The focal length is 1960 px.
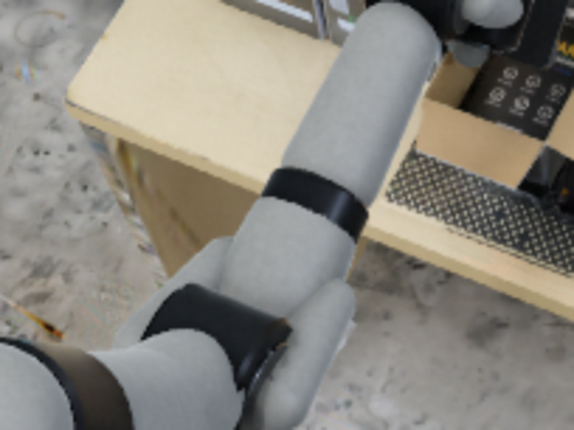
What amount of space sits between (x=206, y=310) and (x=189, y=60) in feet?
1.753

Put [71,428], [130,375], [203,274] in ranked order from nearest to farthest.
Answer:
[71,428] → [130,375] → [203,274]

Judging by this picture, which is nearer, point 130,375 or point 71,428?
point 71,428

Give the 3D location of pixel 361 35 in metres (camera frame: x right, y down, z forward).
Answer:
(0.045, -0.108, 1.173)

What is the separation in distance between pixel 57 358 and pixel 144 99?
0.716 meters

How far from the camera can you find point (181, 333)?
41.64 inches

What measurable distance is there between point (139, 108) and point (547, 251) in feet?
1.144

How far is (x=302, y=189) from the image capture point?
1.135 meters

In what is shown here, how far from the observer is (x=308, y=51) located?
1.567 m

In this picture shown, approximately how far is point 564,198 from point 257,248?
37.3 cm

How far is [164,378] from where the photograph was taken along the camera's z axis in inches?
38.56

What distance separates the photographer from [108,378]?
902mm

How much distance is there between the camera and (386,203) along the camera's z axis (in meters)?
1.491

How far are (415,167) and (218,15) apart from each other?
219 millimetres

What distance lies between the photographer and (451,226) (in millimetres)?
1475

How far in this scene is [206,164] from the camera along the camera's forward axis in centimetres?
154.3

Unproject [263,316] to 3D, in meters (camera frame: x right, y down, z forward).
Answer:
(-0.013, 0.056, 1.080)

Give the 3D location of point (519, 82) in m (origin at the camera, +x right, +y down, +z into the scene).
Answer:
(0.180, -0.103, 1.511)

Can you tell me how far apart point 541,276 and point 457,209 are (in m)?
0.085

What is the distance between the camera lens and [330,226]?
1131mm

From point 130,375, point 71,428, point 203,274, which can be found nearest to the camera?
point 71,428

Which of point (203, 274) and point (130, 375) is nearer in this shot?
point (130, 375)

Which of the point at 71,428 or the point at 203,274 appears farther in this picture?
the point at 203,274
